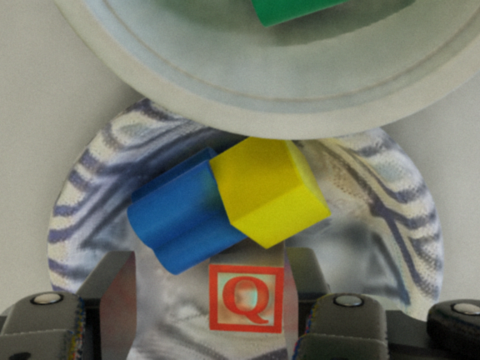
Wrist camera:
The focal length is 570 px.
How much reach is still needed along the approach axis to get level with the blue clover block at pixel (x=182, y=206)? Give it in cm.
7.2 cm
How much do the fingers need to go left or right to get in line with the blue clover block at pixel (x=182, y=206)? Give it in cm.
1.4 cm left
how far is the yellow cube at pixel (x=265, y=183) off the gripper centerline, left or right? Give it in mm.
16 mm right
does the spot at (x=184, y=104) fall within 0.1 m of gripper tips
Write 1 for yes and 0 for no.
1
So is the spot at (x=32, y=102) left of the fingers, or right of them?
left
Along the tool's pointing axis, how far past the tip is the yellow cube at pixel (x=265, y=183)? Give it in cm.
6.2 cm
